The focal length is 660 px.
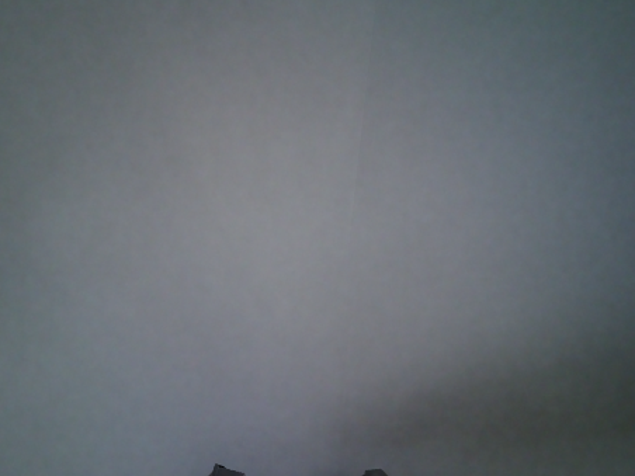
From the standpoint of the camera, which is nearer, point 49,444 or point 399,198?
point 399,198

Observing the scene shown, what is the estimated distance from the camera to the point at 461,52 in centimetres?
7.7

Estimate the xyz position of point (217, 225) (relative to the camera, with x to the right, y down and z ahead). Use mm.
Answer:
(-14, -2, 91)

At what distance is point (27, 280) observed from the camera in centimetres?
9.6

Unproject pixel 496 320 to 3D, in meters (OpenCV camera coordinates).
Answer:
(0.027, 0.013, 0.101)

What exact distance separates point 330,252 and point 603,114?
39mm

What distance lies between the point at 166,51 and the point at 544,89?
45 millimetres

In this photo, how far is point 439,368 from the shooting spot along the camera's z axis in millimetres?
106

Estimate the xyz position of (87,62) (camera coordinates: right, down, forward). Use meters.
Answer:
(-0.027, -0.021, 0.078)

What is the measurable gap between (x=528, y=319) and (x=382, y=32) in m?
0.05

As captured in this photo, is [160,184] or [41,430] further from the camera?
[41,430]

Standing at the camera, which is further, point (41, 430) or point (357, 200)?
point (41, 430)

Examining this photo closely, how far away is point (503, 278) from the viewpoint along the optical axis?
0.10 m

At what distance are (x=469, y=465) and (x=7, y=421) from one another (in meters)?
0.08

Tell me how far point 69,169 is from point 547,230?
6.5 centimetres

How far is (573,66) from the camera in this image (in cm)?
7.8

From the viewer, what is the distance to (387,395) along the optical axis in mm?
110

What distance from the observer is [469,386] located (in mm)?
109

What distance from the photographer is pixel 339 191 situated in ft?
0.29

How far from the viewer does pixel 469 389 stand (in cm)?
10.9

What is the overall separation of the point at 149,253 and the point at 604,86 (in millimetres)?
63
